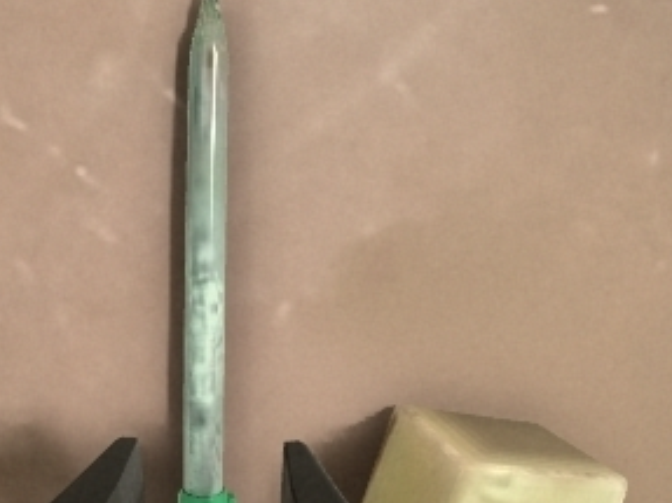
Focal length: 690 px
**Is the camera more than 22 cm away from the pen at (207,54)?**
no

**Work out how far the surface at (579,457) is from the camera's viewpoint. No need to be exact. Answer in a sentence.**
The camera sees the surface at (579,457) at a depth of 12 cm.

**Let me know the depth of the surface at (136,492). No need to be exact. Answer in a sentence.**
The picture puts the surface at (136,492) at a depth of 10 cm.

**Find the depth of the surface at (218,207). No need to be exact. Answer in a sentence.**
The picture puts the surface at (218,207) at a depth of 13 cm.

**Estimate how far from the lens the surface at (474,424) is. No need to be exact. Answer in a sentence.**
The z-distance from the camera to the surface at (474,424) is 14 cm.

**Quick one: the surface at (481,417) or the surface at (214,129), which is farther out from the camera? Answer in a sentence.**
Between the surface at (481,417) and the surface at (214,129), the one that lies farther from the camera is the surface at (481,417).

**the depth at the surface at (221,61)? No need to be exact. Answer in a sentence.**
The surface at (221,61) appears at a camera distance of 12 cm.

